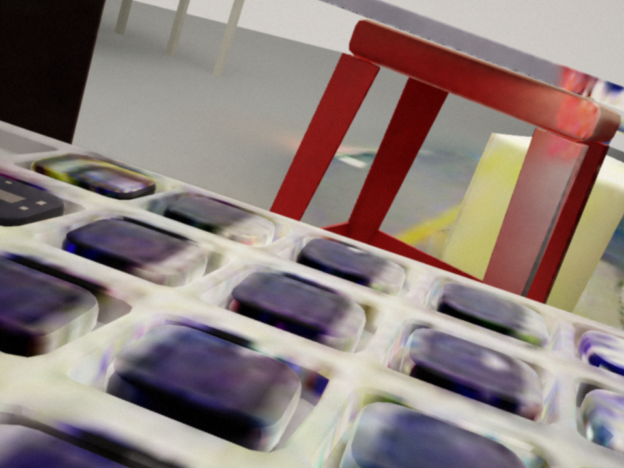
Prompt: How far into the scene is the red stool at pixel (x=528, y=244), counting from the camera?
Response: 77.7 cm.

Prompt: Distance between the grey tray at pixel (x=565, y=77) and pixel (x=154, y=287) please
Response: 64.7 cm.

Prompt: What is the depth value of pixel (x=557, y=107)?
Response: 75.6 cm.

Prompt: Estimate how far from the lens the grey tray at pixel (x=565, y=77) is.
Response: 75.4 cm.

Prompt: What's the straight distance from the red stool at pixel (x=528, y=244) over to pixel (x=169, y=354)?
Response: 65.8 cm.

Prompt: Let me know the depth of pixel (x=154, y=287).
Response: 21.7 cm.

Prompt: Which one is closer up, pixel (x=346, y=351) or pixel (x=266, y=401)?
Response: Pixel (x=266, y=401).

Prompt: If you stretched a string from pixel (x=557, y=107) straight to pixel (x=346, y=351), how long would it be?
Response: 61.3 cm.

